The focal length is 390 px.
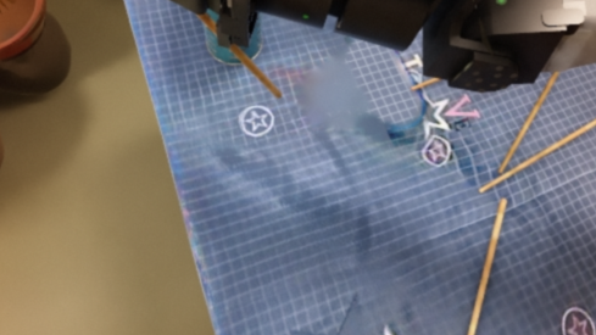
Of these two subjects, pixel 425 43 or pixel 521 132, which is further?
pixel 521 132

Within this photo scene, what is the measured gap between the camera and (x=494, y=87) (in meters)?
0.258

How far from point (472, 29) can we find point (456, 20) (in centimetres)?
1.4

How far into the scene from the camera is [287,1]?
0.784ft

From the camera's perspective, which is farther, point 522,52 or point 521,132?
point 521,132

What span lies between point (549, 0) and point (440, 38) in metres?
0.063

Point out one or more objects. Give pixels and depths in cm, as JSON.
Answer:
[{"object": "plain brown chopstick", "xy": [261, 74], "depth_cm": 38.3}, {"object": "wooden chopstick", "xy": [497, 227], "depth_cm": 48.2}]

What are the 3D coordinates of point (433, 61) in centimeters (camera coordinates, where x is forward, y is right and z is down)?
(25.1, 8.7, -6.9)

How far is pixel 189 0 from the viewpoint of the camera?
255mm

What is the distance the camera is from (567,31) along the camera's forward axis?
226mm

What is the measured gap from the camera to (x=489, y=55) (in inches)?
9.32

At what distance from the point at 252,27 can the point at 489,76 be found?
0.158m

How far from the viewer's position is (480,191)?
49.6 centimetres

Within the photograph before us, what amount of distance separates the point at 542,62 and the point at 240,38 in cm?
19.5

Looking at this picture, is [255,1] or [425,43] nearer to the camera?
[255,1]

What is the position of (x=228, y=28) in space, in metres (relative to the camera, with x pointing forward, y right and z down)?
(0.239, -0.043, -0.085)

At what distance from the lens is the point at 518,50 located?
0.242m

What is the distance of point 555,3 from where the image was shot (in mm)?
228
